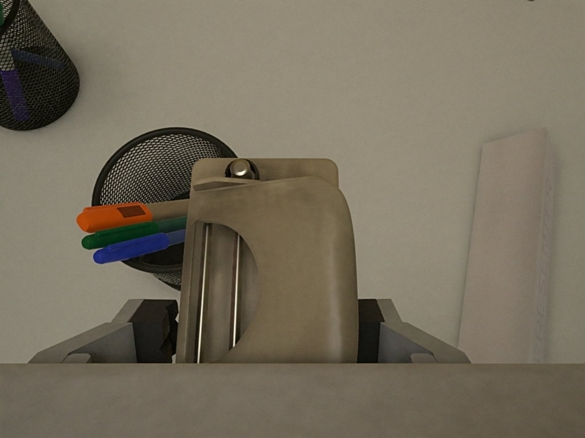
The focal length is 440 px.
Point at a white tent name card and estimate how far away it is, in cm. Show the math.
Position in the image: (521, 202)
Endpoints: (470, 242), (551, 247)
Span in pixels = sqrt((551 - 470)**2 + (247 - 242)**2) = 81 px
Actual span ~ 5.9 cm
Depth = focal length * actual span / span in pixels = 440 * 5.9 / 81 = 32.0 cm
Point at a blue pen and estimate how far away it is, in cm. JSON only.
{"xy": [141, 245], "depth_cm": 24.0}
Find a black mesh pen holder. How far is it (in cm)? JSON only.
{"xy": [100, 182], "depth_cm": 25.2}
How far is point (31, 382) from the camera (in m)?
0.083
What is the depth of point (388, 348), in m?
0.122
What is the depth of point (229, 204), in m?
0.133
